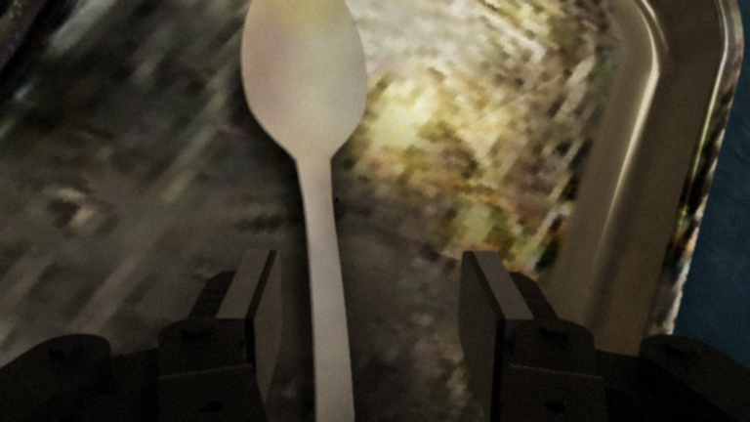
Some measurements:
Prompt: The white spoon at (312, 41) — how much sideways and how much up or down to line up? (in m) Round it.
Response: Left 0.01 metres, then up 0.05 metres.

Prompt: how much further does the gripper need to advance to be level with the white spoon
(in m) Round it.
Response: 0.05 metres.

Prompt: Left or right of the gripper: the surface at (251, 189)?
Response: Left.

